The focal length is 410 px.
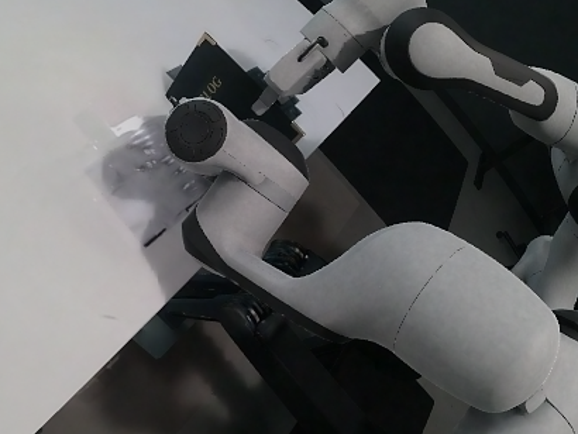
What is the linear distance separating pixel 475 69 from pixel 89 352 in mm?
588

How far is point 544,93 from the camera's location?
449 mm

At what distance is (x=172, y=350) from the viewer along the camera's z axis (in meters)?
1.238

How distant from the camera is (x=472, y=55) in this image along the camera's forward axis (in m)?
0.425

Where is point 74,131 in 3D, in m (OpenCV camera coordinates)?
(-0.335, -0.133, 0.566)

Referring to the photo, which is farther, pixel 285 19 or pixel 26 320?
pixel 285 19

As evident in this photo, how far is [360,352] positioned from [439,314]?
0.884m

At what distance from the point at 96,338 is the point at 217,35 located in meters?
0.716

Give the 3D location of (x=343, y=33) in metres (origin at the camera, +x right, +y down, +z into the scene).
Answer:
(0.076, -0.240, 0.497)

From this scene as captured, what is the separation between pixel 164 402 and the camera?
1145 millimetres

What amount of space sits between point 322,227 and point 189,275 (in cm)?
132.5

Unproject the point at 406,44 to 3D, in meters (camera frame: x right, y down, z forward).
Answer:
(0.137, -0.192, 0.421)

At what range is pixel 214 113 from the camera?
1.334ft

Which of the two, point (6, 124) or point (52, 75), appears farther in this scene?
point (52, 75)

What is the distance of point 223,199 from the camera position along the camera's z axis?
17.67 inches

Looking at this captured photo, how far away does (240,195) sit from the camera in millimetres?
445

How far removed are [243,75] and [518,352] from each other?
540 millimetres

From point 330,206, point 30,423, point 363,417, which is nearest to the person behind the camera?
point 30,423

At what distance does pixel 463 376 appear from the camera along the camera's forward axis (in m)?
0.253

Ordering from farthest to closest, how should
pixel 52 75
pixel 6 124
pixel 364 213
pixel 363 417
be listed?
pixel 364 213
pixel 363 417
pixel 52 75
pixel 6 124

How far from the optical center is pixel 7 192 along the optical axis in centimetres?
46.6

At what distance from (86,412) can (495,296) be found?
3.794ft

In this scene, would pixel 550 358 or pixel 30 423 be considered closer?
pixel 550 358
